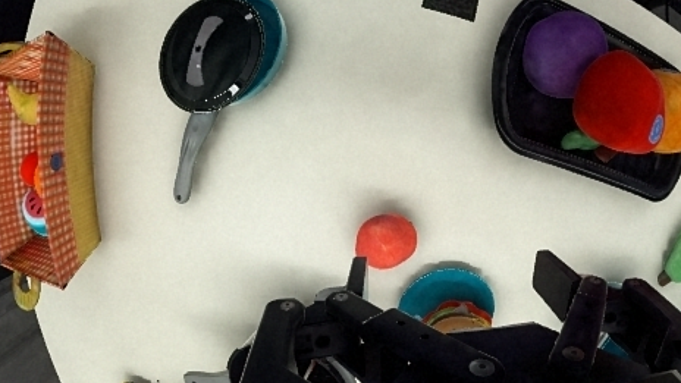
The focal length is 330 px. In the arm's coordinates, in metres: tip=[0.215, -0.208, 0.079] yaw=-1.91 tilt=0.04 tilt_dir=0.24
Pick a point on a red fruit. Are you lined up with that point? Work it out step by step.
Red fruit: pixel (377, 236)
Spot straight below the gripper: (422, 206)
Gap right in the image ≈ -0.040 m
Gap up in the image ≈ -0.011 m
Image right, in the arm's axes = (cos(yaw), sin(yaw)) = (cos(-1.91), sin(-1.91)) = (-0.333, -0.943)
Image up, in the arm's axes = (-sin(yaw), cos(yaw)) = (0.943, -0.333)
Move = gap right × image right + gap up × image up = -0.040 × (-0.333, -0.943) + (-0.011) × (0.943, -0.333) = (0.003, 0.041) m
Goal = tip + move = (0.215, -0.208) + (0.003, 0.041) = (0.218, -0.167) m
Length of the move = √(0.003² + 0.041²) = 0.041 m
Lined up (within 0.02 m)? 0.041 ≥ 0.02, so no
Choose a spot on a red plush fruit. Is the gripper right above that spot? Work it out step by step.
Red plush fruit: pixel (611, 84)
Spot straight below the gripper: (422, 206)
Gap right in the image ≈ 0.123 m
Gap up in the image ≈ 0.108 m
Image right, in the arm's axes = (cos(yaw), sin(yaw)) = (cos(-1.91), sin(-1.91)) = (-0.333, -0.943)
Image up, in the arm's axes = (-sin(yaw), cos(yaw)) = (0.943, -0.333)
Move = gap right × image right + gap up × image up = 0.123 × (-0.333, -0.943) + 0.108 × (0.943, -0.333) = (0.061, -0.152) m
Goal = tip + move = (0.215, -0.208) + (0.061, -0.152) = (0.276, -0.360) m
Length of the move = √(0.061² + (-0.152)²) = 0.164 m
Lined up (within 0.02 m)? 0.164 ≥ 0.02, so no
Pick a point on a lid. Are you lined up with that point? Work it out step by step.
Lid: pixel (190, 65)
Spot straight below the gripper: (422, 206)
Gap right in the image ≈ -0.198 m
Gap up in the image ≈ 0.137 m
Image right, in the arm's axes = (cos(yaw), sin(yaw)) = (cos(-1.91), sin(-1.91)) = (-0.333, -0.943)
Image up, in the arm's axes = (-sin(yaw), cos(yaw)) = (0.943, -0.333)
Move = gap right × image right + gap up × image up = -0.198 × (-0.333, -0.943) + 0.137 × (0.943, -0.333) = (0.195, 0.141) m
Goal = tip + move = (0.215, -0.208) + (0.195, 0.141) = (0.410, -0.067) m
Length of the move = √(0.195² + 0.141²) = 0.241 m
Lined up (within 0.02 m)? 0.241 ≥ 0.02, so no
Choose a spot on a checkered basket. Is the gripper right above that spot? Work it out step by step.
Checkered basket: pixel (81, 232)
Spot straight below the gripper: (422, 206)
Gap right in the image ≈ -0.385 m
Gap up in the image ≈ -0.014 m
Image right, in the arm's axes = (cos(yaw), sin(yaw)) = (cos(-1.91), sin(-1.91)) = (-0.333, -0.943)
Image up, in the arm's axes = (-sin(yaw), cos(yaw)) = (0.943, -0.333)
Move = gap right × image right + gap up × image up = -0.385 × (-0.333, -0.943) + (-0.014) × (0.943, -0.333) = (0.115, 0.368) m
Goal = tip + move = (0.215, -0.208) + (0.115, 0.368) = (0.330, 0.160) m
Length of the move = √(0.115² + 0.368²) = 0.386 m
Lined up (within 0.02 m)? 0.386 ≥ 0.02, so no
